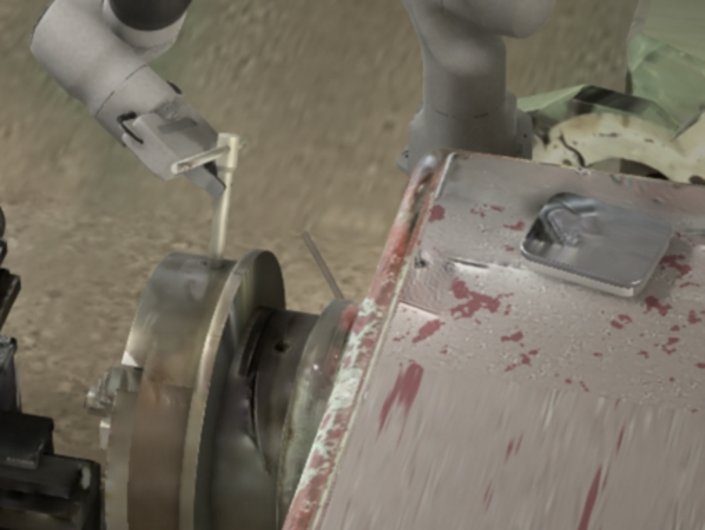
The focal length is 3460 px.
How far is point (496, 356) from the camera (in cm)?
378.8
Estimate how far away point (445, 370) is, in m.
3.773
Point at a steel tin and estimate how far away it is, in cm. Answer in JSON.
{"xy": [552, 245], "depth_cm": 388.8}
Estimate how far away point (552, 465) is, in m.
3.656
